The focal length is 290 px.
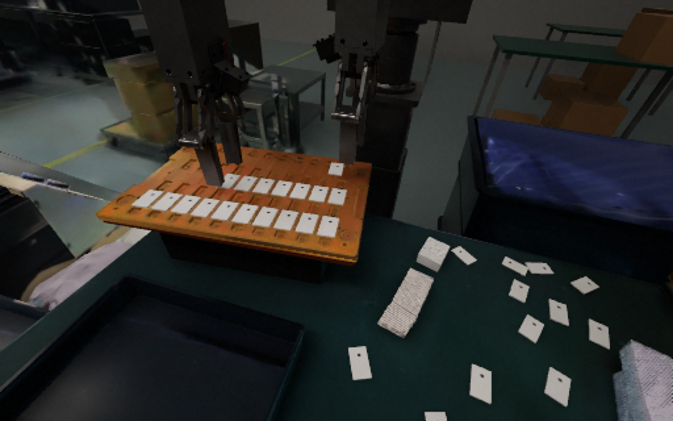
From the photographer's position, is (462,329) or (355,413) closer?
(355,413)

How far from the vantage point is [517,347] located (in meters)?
0.354

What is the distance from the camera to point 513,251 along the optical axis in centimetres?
48.3

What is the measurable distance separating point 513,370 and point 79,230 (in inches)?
30.74

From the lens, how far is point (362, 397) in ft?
0.994

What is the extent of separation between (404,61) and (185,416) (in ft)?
2.296

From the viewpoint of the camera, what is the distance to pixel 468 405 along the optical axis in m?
0.302

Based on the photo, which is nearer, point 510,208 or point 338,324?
point 338,324

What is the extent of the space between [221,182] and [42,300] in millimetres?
418

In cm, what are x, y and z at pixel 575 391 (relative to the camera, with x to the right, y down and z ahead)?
(26.4, 20.0, 31.8)

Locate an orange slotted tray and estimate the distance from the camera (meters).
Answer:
(347,241), 0.334 meters

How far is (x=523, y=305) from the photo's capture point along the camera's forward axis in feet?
1.317

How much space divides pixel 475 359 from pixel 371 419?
14.3 cm

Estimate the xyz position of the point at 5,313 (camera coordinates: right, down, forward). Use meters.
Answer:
(-0.489, 0.153, 0.425)

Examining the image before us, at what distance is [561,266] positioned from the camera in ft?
1.519

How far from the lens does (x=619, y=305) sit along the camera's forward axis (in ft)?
1.344

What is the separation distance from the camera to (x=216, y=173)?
36.5cm

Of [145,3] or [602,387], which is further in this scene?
[602,387]
